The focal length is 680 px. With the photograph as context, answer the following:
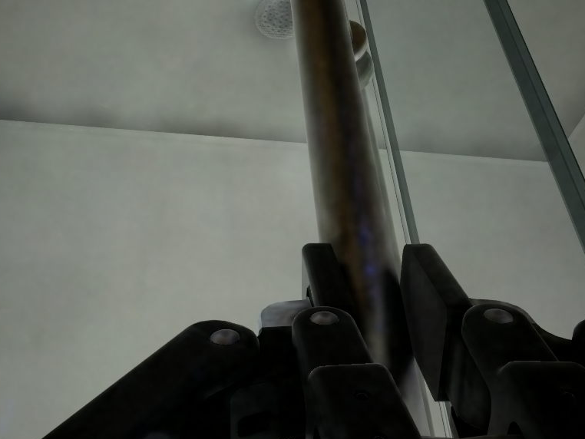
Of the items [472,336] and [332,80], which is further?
[332,80]

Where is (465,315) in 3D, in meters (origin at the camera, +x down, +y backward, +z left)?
(0.018, -0.128, -0.032)

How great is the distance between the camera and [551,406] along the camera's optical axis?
0.093m

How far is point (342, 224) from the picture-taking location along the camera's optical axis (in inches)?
6.86

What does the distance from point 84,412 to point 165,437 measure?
0.012 metres

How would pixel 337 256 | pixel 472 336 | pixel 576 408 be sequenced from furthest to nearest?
pixel 337 256 > pixel 472 336 > pixel 576 408

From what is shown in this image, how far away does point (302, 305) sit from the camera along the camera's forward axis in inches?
5.50

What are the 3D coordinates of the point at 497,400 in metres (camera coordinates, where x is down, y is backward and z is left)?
(0.028, -0.106, -0.032)

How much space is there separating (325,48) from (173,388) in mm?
144

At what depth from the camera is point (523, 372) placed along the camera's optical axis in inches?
3.95

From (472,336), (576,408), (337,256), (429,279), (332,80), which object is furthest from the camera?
(332,80)

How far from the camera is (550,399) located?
94mm

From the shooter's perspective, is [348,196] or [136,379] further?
[348,196]

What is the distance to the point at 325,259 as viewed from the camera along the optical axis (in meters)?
0.155

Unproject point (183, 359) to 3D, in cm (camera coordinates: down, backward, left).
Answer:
(2.3, -11.0, 1.8)

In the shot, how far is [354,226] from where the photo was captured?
0.568 feet

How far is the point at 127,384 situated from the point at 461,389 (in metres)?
0.064

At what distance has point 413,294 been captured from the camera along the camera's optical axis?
160 mm

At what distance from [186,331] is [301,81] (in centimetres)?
12.1

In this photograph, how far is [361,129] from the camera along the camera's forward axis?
19.8 cm

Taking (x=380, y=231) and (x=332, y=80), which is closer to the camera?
(x=380, y=231)
